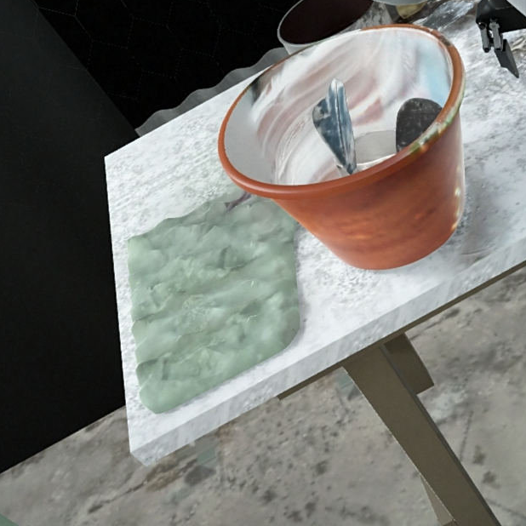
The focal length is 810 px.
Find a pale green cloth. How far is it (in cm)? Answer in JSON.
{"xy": [238, 263], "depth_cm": 103.6}
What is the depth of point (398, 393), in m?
1.108
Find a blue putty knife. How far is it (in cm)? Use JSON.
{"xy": [340, 142], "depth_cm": 97.3}
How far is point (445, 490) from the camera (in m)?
1.276
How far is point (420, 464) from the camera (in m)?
1.215
